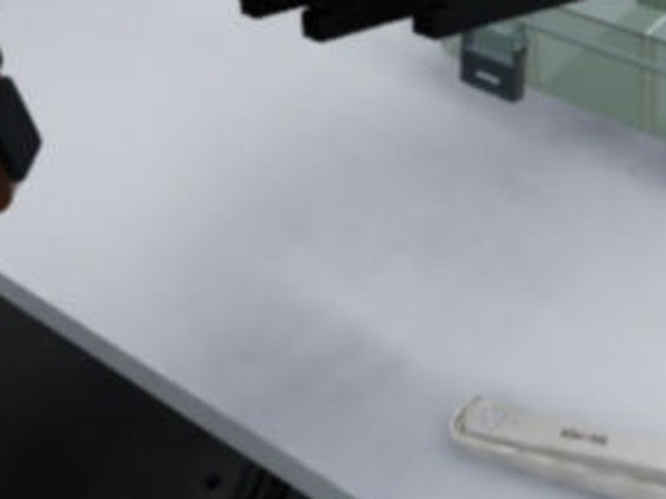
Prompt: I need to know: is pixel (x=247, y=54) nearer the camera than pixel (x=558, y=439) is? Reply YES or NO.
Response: NO.

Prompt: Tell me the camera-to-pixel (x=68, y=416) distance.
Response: It's about 615 mm away.

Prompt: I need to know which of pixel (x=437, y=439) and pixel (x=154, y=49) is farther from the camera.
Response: My answer is pixel (x=154, y=49).

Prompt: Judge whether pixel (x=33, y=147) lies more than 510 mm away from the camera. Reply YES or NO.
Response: NO.

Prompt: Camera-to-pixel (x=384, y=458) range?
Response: It's 254 mm away.

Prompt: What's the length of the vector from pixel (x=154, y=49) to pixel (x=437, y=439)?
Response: It comes to 245 mm.

